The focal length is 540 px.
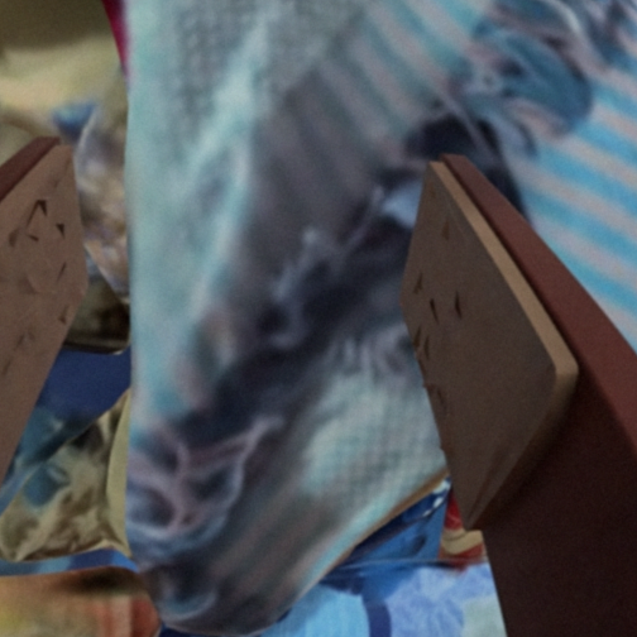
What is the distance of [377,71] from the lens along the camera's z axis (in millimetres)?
98

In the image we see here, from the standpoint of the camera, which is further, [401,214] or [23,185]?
[401,214]

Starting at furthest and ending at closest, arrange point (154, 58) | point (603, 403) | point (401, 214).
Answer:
point (401, 214)
point (154, 58)
point (603, 403)

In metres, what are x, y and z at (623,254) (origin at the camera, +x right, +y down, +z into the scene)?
(0.065, -0.011, 0.101)

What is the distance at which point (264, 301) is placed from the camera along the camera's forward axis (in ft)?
0.305

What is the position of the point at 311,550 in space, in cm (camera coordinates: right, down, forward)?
(0.0, 5.3, 11.5)

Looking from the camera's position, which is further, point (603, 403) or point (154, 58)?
point (154, 58)

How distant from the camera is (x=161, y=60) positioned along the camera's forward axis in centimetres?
8.0

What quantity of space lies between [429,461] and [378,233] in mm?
56

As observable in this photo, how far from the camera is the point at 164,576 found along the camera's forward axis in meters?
0.099

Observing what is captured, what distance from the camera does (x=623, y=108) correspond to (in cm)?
9.7

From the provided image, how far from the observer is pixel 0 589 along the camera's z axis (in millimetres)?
156

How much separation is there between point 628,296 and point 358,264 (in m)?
0.060

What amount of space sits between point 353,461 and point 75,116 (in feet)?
0.339

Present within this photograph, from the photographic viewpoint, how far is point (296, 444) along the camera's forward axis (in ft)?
0.360

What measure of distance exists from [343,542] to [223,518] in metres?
0.036

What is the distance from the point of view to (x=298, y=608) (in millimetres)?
352

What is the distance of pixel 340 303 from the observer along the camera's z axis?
105 millimetres

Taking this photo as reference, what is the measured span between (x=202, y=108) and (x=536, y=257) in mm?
60

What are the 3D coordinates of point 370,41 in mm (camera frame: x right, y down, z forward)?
(12, -54, 95)

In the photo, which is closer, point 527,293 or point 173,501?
point 527,293

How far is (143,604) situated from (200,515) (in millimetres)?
128

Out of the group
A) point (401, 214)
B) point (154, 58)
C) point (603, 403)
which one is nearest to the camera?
point (603, 403)
